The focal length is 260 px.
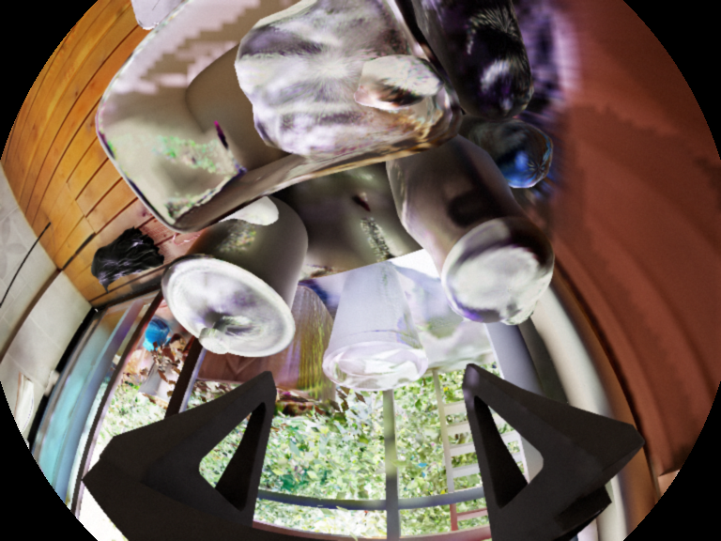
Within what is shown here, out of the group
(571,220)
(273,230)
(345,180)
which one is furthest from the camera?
(345,180)

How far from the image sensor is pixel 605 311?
185 millimetres

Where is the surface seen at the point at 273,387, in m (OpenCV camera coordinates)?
(-0.039, 0.053, 0.105)

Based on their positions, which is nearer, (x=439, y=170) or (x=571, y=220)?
(x=439, y=170)

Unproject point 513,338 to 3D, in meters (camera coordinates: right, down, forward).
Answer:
(0.240, 0.106, 0.348)

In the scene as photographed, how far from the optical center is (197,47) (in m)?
0.171

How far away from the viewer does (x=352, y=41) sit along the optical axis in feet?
0.462

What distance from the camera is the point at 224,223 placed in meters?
0.298

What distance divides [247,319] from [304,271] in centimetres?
22.0

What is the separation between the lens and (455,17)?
119 mm

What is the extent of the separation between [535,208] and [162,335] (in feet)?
5.282

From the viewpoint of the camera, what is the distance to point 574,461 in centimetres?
3.2

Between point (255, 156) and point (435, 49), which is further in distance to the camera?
point (255, 156)

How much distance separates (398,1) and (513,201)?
0.552 feet

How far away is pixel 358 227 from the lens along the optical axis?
1.386ft

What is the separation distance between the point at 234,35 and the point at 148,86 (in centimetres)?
11.7

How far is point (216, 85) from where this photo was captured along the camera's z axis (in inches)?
9.95
